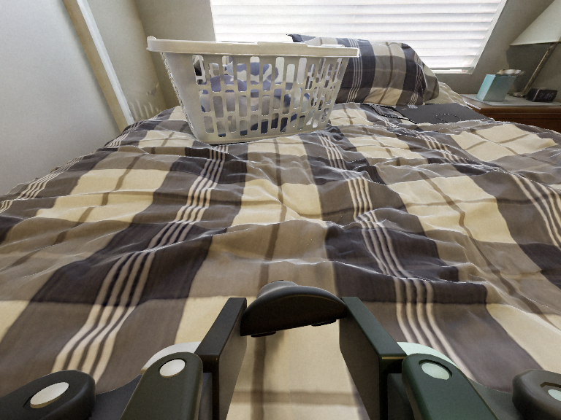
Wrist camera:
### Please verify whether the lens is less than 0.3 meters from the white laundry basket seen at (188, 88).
nope

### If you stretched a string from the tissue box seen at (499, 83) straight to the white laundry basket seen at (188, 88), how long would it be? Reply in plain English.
Around 1.762 meters, point to point.

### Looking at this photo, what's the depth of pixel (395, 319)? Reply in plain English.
0.226 meters.

